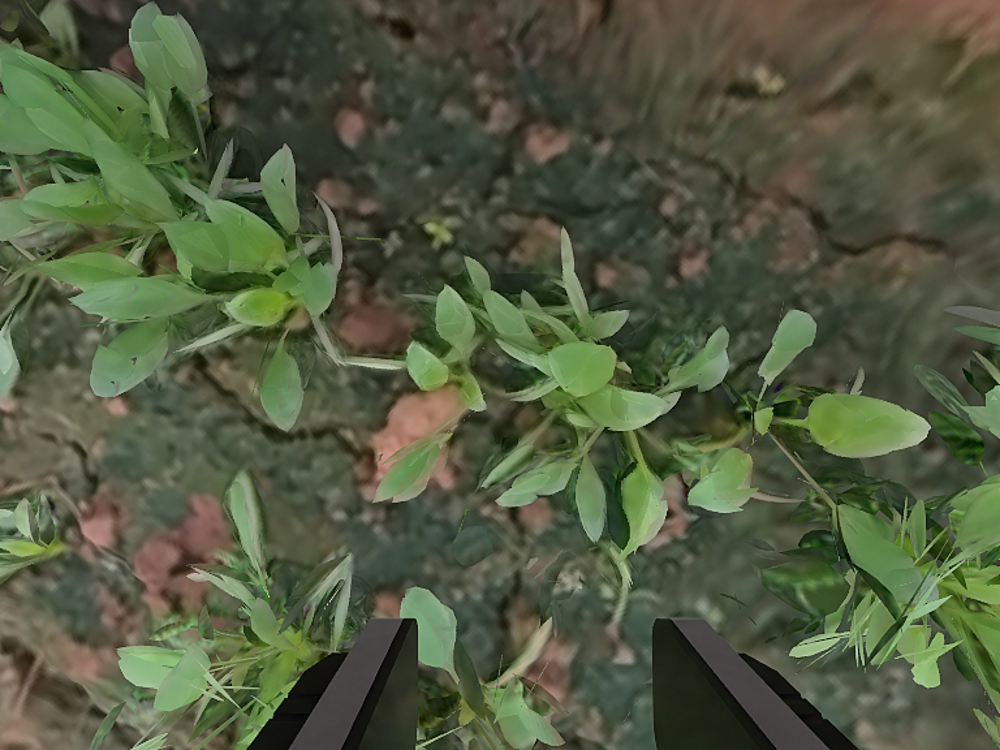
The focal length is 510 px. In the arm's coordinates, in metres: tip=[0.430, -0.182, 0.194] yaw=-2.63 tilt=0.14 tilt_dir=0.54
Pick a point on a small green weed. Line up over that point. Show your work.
Small green weed: at (425, 611)
Spot straight below the gripper: (557, 520)
Gap right in the image ≈ -0.040 m
Gap up in the image ≈ -0.022 m
Image right, in the arm's axes = (cos(yaw), sin(yaw)) = (cos(-2.63), sin(-2.63)) = (-0.872, -0.490)
Image up, in the arm's axes = (-sin(yaw), cos(yaw)) = (0.490, -0.872)
Move = gap right * image right + gap up * image up = -0.040 * (-0.872, -0.490) + (-0.022) * (0.490, -0.872) = (0.024, 0.039) m
Goal = tip + move = (0.430, -0.182) + (0.024, 0.039) = (0.454, -0.143) m
Length of the move = sqrt(0.024^2 + 0.039^2) = 0.046 m
Lined up before moving (within 0.02 m)? 0.046 >= 0.02, so no
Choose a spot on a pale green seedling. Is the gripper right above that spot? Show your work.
Pale green seedling: at (288, 212)
Spot straight below the gripper: (557, 520)
Gap right in the image ≈ -0.077 m
Gap up in the image ≈ 0.100 m
Image right, in the arm's axes = (cos(yaw), sin(yaw)) = (cos(-2.63), sin(-2.63)) = (-0.872, -0.490)
Image up, in the arm's axes = (-sin(yaw), cos(yaw)) = (0.490, -0.872)
Move = gap right * image right + gap up * image up = -0.077 * (-0.872, -0.490) + 0.100 * (0.490, -0.872) = (0.116, -0.049) m
Goal = tip + move = (0.430, -0.182) + (0.116, -0.049) = (0.546, -0.231) m
Length of the move = sqrt(0.116^2 + (-0.049)^2) = 0.126 m
Lined up (within 0.02 m)? 0.126 >= 0.02, so no
